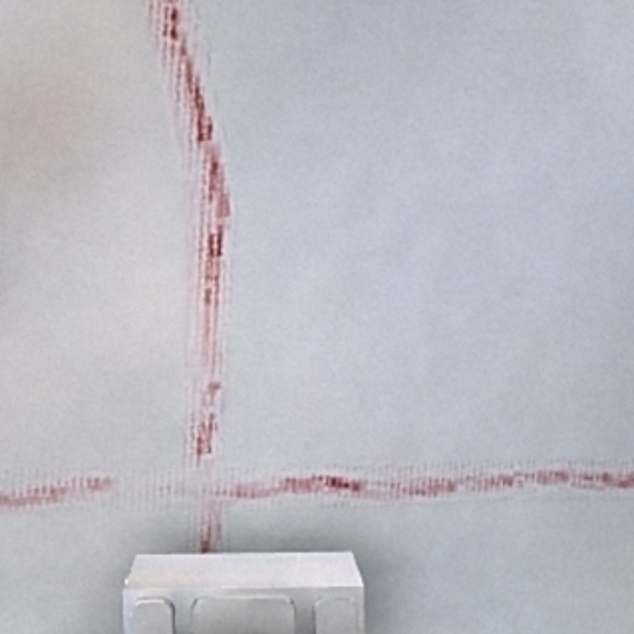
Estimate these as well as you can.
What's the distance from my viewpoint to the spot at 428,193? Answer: I'd say 19.9 cm.
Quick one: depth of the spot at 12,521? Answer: Looks like 19.6 cm.
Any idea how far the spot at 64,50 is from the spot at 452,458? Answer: roughly 9.0 cm
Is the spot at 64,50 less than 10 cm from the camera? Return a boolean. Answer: false
